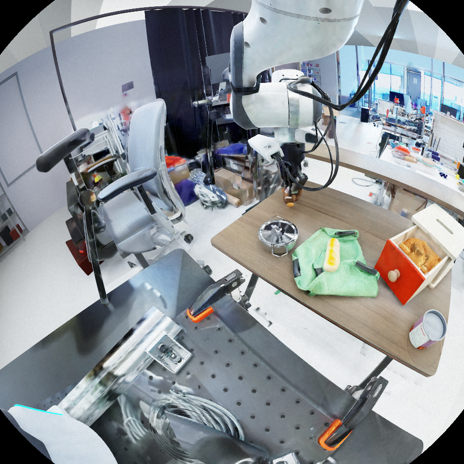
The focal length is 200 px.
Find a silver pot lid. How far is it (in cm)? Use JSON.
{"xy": [279, 232], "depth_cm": 47.3}
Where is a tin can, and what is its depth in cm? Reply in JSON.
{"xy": [432, 319], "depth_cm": 21.0}
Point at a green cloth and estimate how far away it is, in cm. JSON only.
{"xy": [321, 281], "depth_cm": 36.0}
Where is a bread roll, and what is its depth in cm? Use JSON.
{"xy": [334, 254], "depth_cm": 38.6}
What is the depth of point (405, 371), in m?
0.59
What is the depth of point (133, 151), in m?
0.90
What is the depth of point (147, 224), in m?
1.03
